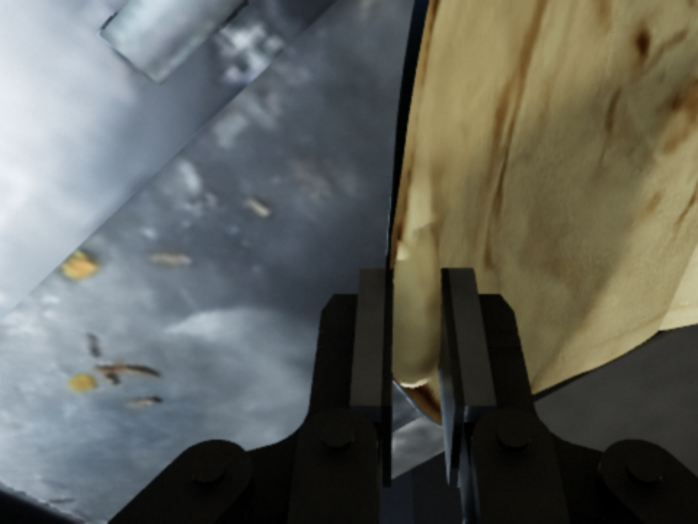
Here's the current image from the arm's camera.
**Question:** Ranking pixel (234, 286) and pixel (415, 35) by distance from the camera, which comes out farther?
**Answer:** pixel (234, 286)

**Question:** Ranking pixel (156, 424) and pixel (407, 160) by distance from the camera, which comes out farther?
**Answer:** pixel (156, 424)

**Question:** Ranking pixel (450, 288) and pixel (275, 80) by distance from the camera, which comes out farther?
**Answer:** pixel (275, 80)

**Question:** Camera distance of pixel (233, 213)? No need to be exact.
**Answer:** 0.26m

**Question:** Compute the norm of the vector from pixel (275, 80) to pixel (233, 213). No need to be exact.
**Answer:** 0.05m

